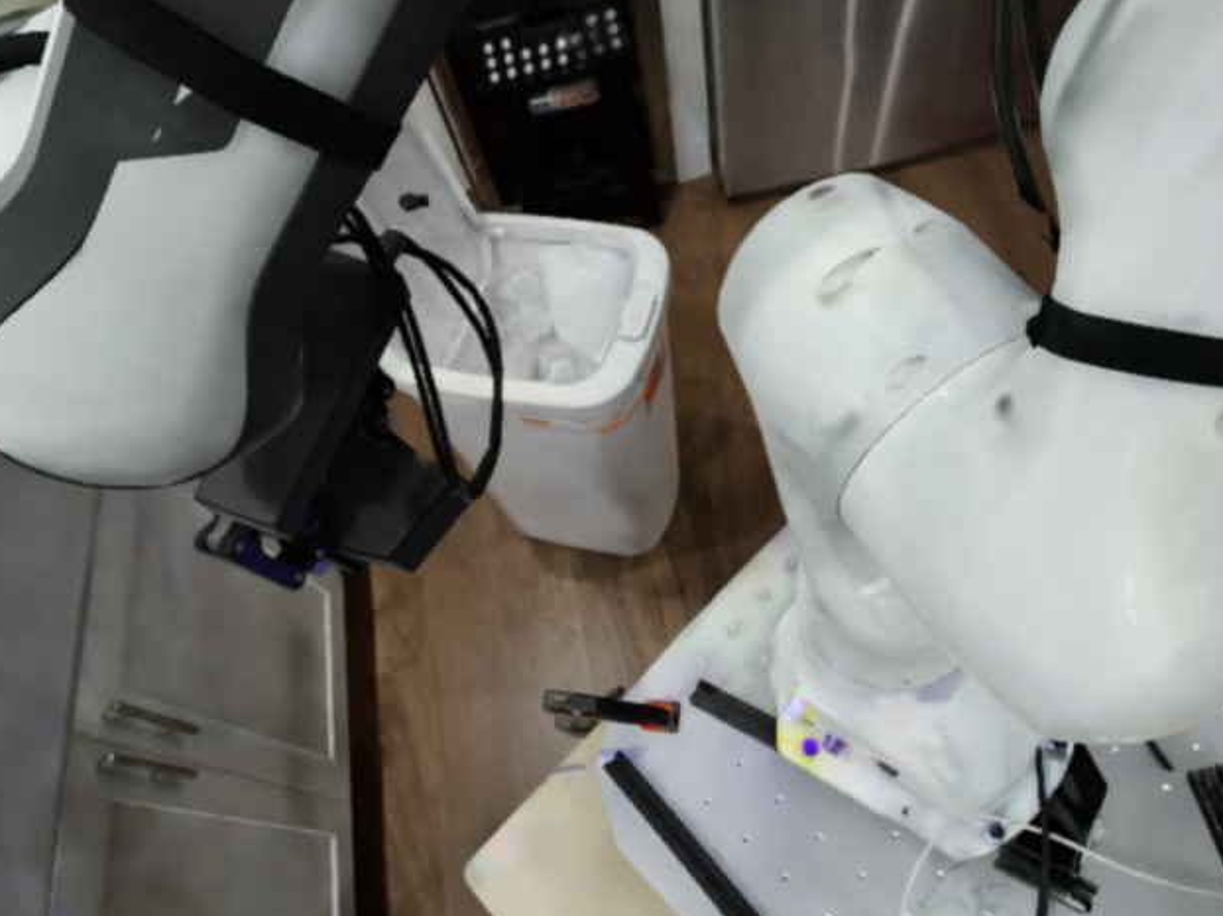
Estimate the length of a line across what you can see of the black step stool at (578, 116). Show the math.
Actual size ~ 28.8 cm
Opposite edges: (501, 133), (636, 105)
Size in the image = sqrt((636 - 501)**2 + (133 - 105)**2) = 138 px
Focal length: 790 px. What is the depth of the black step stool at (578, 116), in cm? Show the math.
Distance = focal length * actual size / size in the image = 790 * 28.8 / 138 = 164.9 cm
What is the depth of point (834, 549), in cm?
38.5
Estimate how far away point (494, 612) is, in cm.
153.8
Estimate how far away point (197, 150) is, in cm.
16.6
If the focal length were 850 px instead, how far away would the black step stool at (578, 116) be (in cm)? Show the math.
Distance = focal length * actual size / size in the image = 850 * 28.8 / 138 = 177.4 cm
